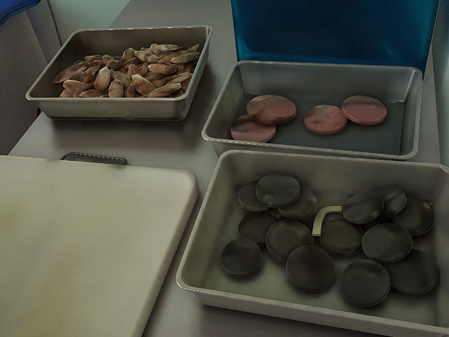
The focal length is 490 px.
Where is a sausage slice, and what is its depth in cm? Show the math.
Position in the image: (285, 112)
Edge pixels: (246, 109), (296, 109)
Apparent span = 296 − 246 = 50 px
Real span ≈ 7.0 cm
Distance = focal length × real span ÷ apparent span = 490 × 7.0 ÷ 50 = 68.6 cm
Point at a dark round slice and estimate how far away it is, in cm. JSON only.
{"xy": [254, 204], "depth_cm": 56.2}
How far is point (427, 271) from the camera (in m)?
0.482
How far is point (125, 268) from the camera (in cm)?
52.2
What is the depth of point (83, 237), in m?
0.560
